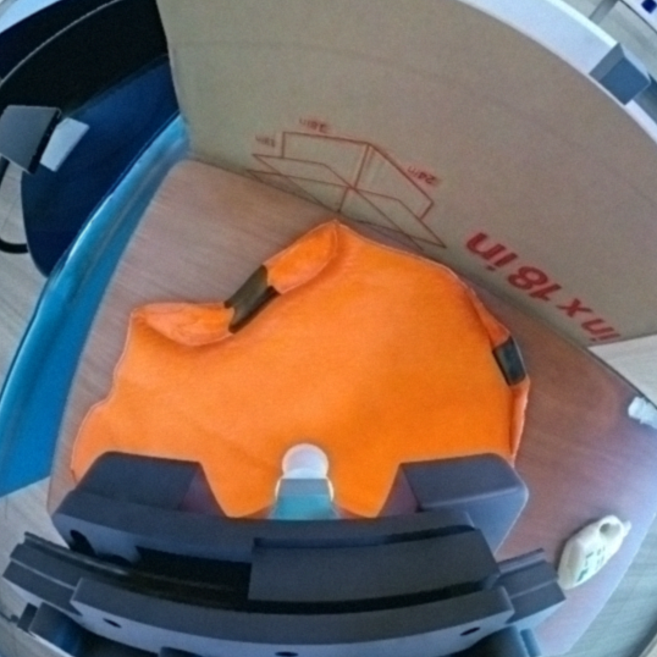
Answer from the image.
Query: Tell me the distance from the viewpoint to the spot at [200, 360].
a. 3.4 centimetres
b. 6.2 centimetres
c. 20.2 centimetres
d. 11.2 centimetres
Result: c.
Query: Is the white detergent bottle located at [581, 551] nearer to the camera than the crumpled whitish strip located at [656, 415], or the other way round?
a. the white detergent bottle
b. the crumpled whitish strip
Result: a.
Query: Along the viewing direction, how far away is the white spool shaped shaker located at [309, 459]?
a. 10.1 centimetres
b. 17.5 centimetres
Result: b.
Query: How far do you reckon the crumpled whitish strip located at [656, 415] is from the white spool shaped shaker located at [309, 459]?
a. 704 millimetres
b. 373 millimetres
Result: b.
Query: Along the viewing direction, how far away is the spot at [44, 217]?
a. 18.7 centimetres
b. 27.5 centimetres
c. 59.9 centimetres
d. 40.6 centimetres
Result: d.
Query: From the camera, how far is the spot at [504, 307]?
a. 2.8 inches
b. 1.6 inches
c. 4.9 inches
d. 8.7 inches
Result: d.
